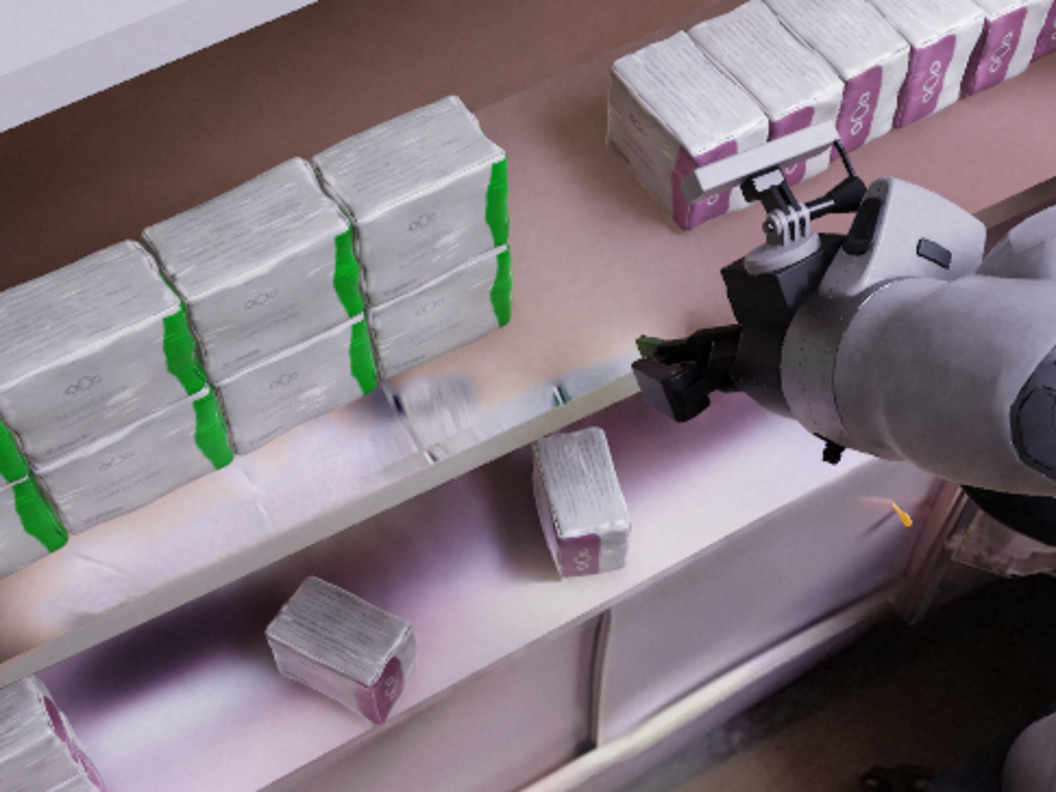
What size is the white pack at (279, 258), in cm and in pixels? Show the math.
Physical size ~ 9.7 cm
Edges: (185, 303), (350, 225)
Size in the image = sqrt((350 - 185)**2 + (303 - 225)**2) = 183 px
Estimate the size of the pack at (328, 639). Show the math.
Physical size ~ 11.8 cm
Edges: (278, 612), (409, 682)
Size in the image = sqrt((409 - 278)**2 + (682 - 612)**2) = 149 px
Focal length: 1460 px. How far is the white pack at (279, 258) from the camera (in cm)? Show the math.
Distance from the camera = focal length * physical size / size in the image = 1460 * 9.7 / 183 = 77.4 cm
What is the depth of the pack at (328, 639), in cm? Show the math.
Distance from the camera = focal length * physical size / size in the image = 1460 * 11.8 / 149 = 115.6 cm
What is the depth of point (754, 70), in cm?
93.9
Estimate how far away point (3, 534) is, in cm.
81.8
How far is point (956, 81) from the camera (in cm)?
100.9
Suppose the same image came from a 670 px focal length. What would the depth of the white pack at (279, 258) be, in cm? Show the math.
Distance from the camera = focal length * physical size / size in the image = 670 * 9.7 / 183 = 35.5 cm
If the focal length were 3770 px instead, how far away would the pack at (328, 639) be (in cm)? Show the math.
Distance from the camera = focal length * physical size / size in the image = 3770 * 11.8 / 149 = 298.6 cm
